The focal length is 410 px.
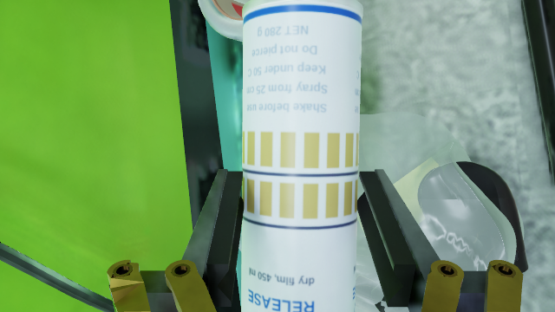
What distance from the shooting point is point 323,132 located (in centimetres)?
18.5

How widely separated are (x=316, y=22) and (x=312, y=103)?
0.117 feet

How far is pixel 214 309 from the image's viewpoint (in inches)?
4.54

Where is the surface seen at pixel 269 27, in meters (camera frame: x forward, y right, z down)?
(0.186, -0.004, -0.058)

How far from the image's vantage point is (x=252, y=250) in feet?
0.650

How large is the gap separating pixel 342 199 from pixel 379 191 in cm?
1.8

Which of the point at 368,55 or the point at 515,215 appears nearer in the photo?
the point at 515,215

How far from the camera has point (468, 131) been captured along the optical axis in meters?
0.257

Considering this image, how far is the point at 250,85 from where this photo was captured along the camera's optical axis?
0.644 feet

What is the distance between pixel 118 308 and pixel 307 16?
0.447 ft

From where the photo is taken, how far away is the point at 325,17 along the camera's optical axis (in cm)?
18.2

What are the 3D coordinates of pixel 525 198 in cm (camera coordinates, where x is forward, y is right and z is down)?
(24.2, 14.7, 2.5)

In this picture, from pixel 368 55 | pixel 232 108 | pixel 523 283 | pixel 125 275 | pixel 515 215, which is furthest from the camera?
pixel 232 108

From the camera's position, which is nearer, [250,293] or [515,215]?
[250,293]

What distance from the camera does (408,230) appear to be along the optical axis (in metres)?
0.156

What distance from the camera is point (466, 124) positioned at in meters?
0.258

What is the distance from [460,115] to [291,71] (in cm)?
13.4
